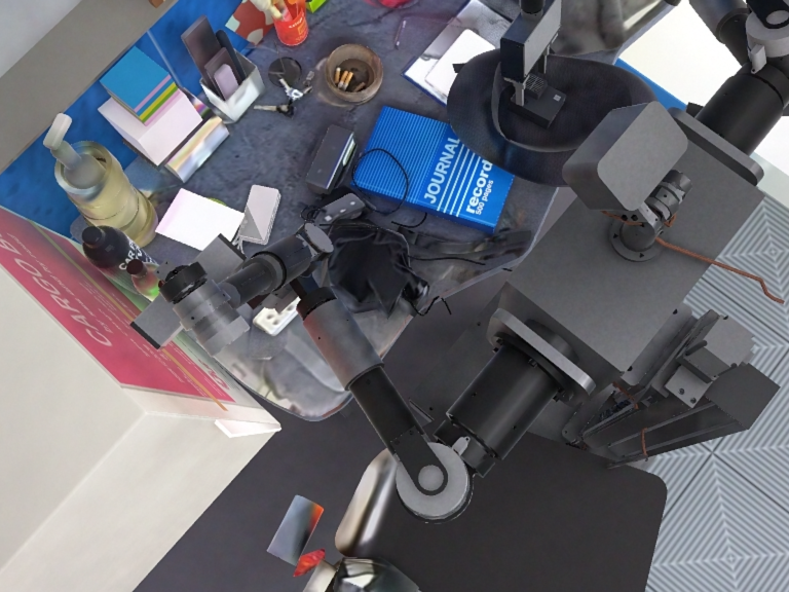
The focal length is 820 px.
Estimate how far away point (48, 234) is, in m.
1.38
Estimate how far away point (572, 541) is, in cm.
178.2
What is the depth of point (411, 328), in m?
2.42
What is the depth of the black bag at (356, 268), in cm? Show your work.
Real size ≈ 16.5 cm
Endpoints: (321, 269), (410, 268)
Size in the image = √((410 − 321)² + (269 − 268)²) = 89 px
Distance from the camera = focal length × real size / size in the image = 820 × 16.5 / 89 = 152.0 cm
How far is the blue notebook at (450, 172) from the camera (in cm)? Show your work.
Real size ≈ 28.7 cm
Endpoints: (367, 144), (508, 192)
Size in the image = √((508 − 367)² + (192 − 144)²) = 149 px
Distance from the camera = focal length × real size / size in the image = 820 × 28.7 / 149 = 157.9 cm
